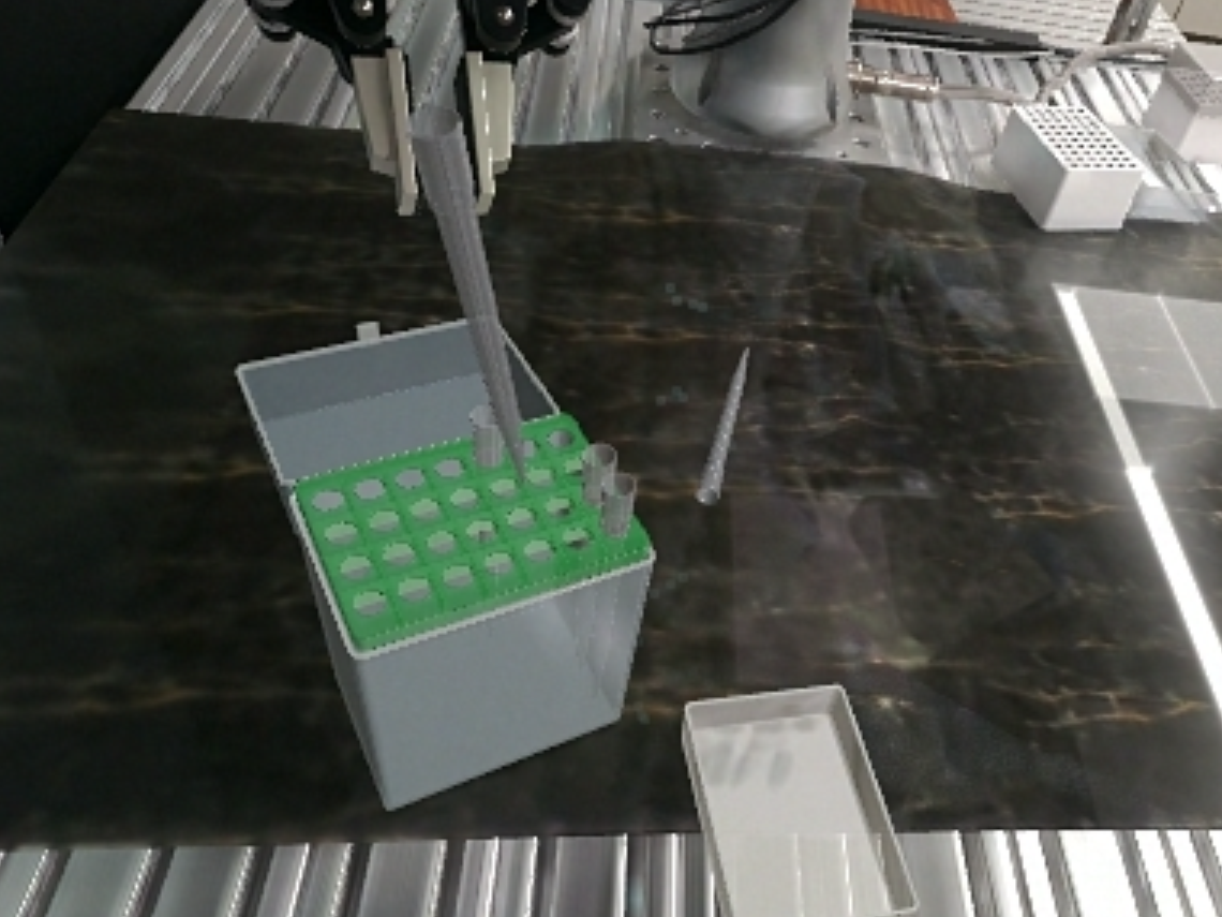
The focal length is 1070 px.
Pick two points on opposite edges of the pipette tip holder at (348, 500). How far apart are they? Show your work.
Actual size ≈ 21.5 cm
Edges: (398, 331), (541, 749)
Size in pixels = √((541 − 398)² + (749 − 331)²) = 442 px
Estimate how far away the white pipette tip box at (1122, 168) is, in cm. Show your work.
Actual size ≈ 18.5 cm
Edges: (993, 168), (1196, 168)
Size in pixels = 1196 − 993 = 203 px
Distance = focal length × actual size / size in pixels = 1070 × 18.5 / 203 = 97.5 cm
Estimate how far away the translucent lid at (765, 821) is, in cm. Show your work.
Actual size ≈ 8.6 cm
Edges: (704, 836), (880, 796)
Size in pixels = √((880 − 704)² + (836 − 796)²) = 180 px
Distance = focal length × actual size / size in pixels = 1070 × 8.6 / 180 = 51.1 cm
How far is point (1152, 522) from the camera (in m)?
0.688
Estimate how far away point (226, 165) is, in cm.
80.4
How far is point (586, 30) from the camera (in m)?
1.083
